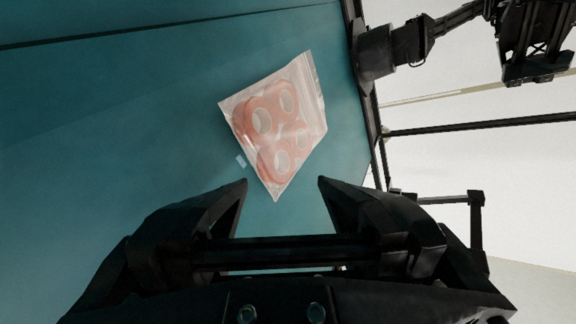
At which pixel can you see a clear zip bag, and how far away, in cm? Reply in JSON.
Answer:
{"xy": [280, 137], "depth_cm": 25.2}

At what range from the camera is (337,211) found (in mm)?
138

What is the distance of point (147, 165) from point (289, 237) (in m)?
0.132

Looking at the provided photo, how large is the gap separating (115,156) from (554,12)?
21.04 inches

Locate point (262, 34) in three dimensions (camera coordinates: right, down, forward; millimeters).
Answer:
(-35, -173, 257)

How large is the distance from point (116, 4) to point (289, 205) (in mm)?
274

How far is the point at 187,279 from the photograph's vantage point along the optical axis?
83mm

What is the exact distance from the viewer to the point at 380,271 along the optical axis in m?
0.082

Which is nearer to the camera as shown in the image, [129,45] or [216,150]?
[129,45]

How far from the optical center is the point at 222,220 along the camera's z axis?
138mm

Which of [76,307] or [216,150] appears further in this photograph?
[216,150]

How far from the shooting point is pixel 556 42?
25.5 centimetres

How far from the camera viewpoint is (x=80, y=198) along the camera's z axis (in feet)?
0.402

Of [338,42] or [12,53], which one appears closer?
[12,53]

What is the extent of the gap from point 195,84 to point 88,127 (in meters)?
0.088

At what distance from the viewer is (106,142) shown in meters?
0.133

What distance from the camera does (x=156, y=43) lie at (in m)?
0.157

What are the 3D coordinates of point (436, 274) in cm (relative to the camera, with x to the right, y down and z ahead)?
(6.4, 4.8, 8.2)
